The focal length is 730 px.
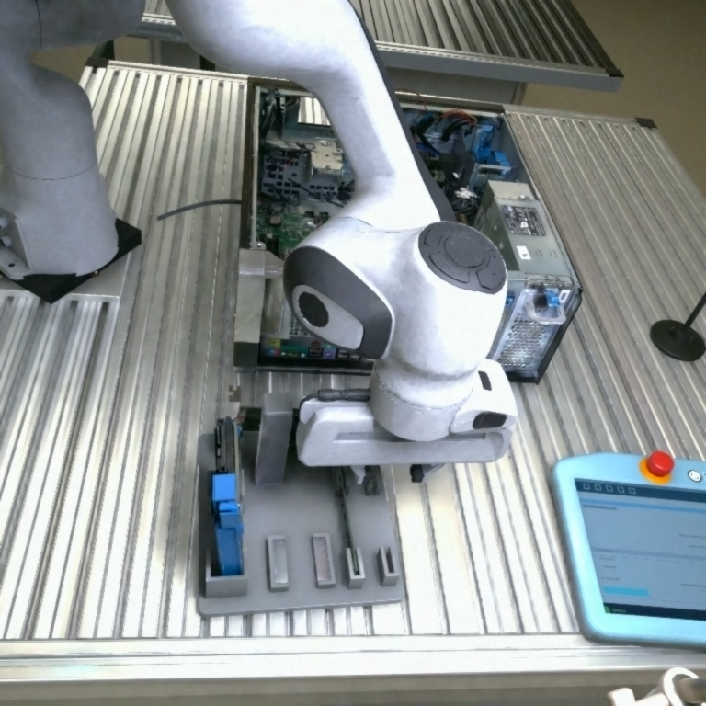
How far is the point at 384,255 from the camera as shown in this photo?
54.4 centimetres

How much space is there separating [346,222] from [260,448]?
27.7 cm

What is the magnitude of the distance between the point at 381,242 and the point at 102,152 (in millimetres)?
848

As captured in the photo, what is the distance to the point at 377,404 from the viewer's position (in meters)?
0.624

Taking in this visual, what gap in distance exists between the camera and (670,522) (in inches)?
33.08

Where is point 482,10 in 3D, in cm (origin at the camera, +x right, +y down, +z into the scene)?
(34.5, -91.4, 194.6)

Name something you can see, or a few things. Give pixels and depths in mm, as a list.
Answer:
- ram module (343, 503): 796 mm

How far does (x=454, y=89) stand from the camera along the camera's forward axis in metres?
2.379

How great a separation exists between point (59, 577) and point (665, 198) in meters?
1.235

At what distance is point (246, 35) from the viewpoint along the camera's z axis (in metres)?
0.477

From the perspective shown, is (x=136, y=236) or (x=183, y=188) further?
(x=183, y=188)

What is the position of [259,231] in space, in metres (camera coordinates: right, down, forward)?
(-0.142, -0.185, 1.107)

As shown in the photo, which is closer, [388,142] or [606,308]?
[388,142]

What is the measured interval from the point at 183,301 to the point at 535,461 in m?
0.517

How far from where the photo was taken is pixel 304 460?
0.672 m

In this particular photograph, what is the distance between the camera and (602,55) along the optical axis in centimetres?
186.1

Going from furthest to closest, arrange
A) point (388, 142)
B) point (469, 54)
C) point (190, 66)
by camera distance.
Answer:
point (190, 66)
point (469, 54)
point (388, 142)

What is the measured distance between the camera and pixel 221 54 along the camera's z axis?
496 millimetres
